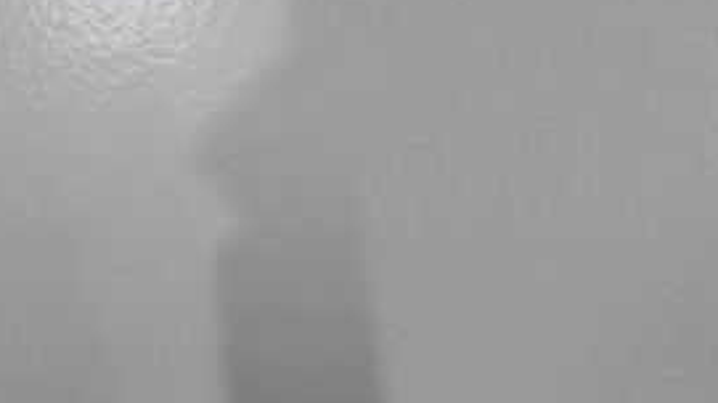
From this vantage point, how far off is point (22,242)? Report lengths in millimetres. Number only. 123
Point (14,123) closer than 230 millimetres to the lens? (yes/no) yes
Roughly how far is point (14,123) from point (602,1) in the actual scene? Report lengths in millimetres. Number only. 83
I'd like the distance from the camera to point (192,298). Report lengths in millimetres. Number only. 125
depth of point (419,49)
Report lengths in millimetres. Number only. 115
How far away from the viewer does point (695,99) sit? Report lengths in millimetres. Number only. 117
For the log: distance between point (22,242) and point (695,99)? Report lengths in millimetres. Number only. 98
